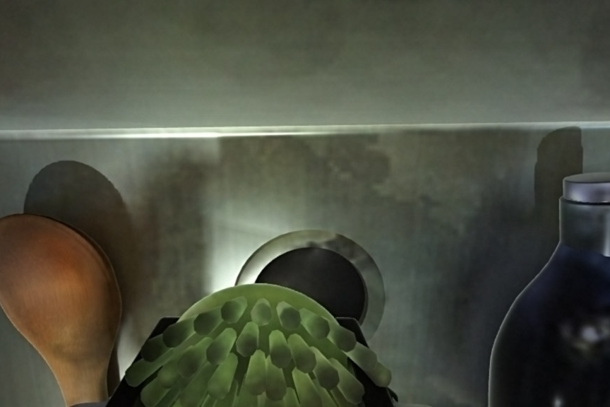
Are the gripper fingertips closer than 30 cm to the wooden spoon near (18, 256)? yes
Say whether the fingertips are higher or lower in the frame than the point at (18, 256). lower
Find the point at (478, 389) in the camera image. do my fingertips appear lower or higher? higher
